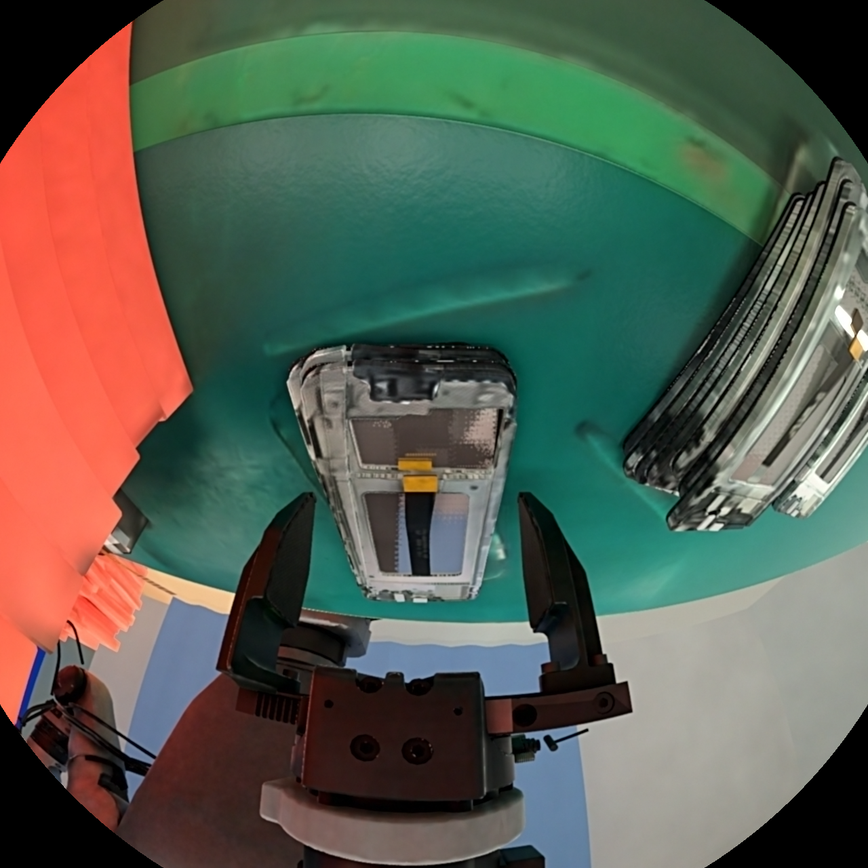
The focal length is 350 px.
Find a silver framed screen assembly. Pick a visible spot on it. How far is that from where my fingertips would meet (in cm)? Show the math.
Where the fingertips would meet: pixel (413, 493), depth: about 13.7 cm
Silver framed screen assembly: pixel (426, 523), depth: about 15.2 cm
Forward = object depth - fingertip depth = 15.2 - 13.7 = 1.5 cm
Right of the fingertips: about 0.5 cm
Down from the fingertips: about 1.6 cm
Straight-line distance = sqrt(forward^2 + right^2 + down^2) = sqrt(1.5^2 + 0.5^2 + 1.6^2) = 2.2 cm
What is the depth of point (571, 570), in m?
0.102
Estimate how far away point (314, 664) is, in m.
0.288
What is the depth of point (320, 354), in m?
0.109
